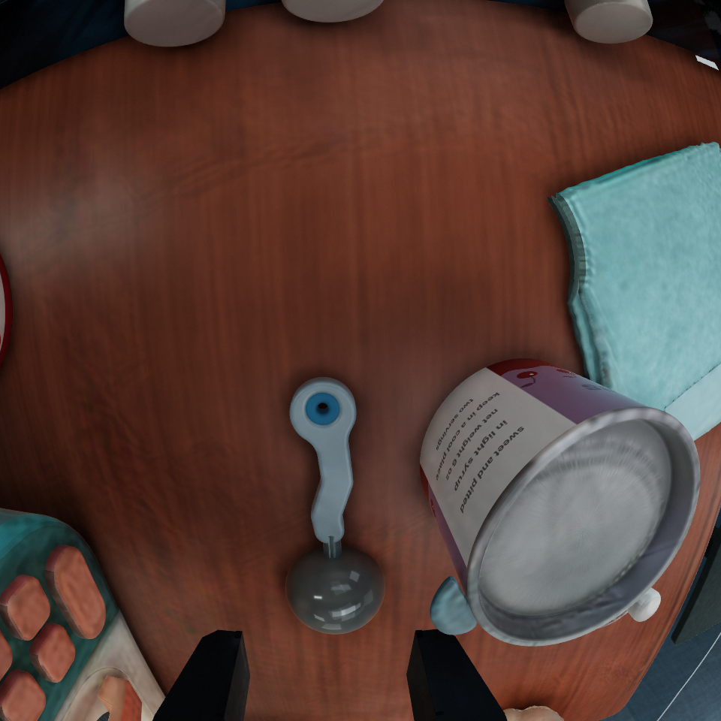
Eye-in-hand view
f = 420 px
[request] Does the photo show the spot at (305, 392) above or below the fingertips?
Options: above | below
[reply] above
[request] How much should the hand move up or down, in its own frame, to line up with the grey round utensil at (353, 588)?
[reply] Up: 1.2 cm.
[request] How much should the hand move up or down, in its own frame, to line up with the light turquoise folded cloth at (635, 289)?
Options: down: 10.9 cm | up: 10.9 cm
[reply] up: 10.9 cm
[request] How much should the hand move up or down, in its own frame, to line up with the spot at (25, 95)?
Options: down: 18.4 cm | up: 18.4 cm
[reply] up: 18.4 cm
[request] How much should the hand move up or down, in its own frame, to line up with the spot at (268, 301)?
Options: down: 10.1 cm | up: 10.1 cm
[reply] up: 10.1 cm
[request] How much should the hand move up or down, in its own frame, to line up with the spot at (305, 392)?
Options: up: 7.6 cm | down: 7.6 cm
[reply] up: 7.6 cm
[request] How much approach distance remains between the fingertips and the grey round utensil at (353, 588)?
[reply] 1.8 cm.
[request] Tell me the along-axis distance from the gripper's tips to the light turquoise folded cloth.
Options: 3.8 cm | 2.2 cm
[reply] 2.2 cm
